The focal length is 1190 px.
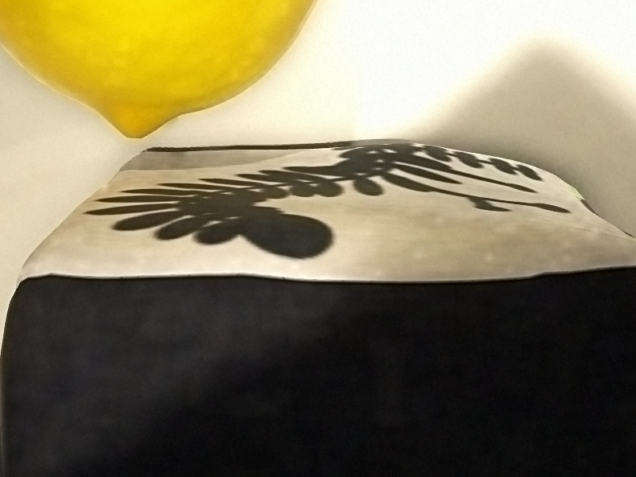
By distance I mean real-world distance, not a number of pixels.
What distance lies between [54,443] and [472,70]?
10.1cm

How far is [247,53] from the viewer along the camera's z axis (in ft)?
0.510

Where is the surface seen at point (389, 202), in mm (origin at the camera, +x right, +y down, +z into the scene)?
(9, -5, 149)

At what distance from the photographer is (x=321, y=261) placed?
127mm

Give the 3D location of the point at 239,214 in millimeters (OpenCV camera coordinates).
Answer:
(-9, -3, 138)

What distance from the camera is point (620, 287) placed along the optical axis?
12.4 centimetres

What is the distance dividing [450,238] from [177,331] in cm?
3.2

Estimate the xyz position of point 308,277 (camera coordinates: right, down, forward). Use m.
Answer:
(-0.001, 0.004, 0.125)

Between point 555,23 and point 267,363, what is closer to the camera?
point 267,363

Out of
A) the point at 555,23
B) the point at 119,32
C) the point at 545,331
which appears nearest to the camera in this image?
the point at 545,331

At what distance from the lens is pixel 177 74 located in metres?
0.153

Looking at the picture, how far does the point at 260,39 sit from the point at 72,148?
58mm

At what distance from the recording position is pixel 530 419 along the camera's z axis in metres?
0.125

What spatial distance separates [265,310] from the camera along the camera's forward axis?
0.407 ft

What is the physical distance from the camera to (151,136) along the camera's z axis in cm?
20.0

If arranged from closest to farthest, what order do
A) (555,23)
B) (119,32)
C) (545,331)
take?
(545,331)
(119,32)
(555,23)

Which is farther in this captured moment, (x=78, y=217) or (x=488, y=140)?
(x=488, y=140)

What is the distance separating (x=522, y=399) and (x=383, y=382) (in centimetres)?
1.5

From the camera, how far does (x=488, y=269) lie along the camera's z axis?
126 mm

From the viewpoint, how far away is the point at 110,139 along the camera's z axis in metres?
0.200

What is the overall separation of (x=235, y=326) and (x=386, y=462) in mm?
21

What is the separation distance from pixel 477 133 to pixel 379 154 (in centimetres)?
2.8

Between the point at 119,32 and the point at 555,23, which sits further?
the point at 555,23
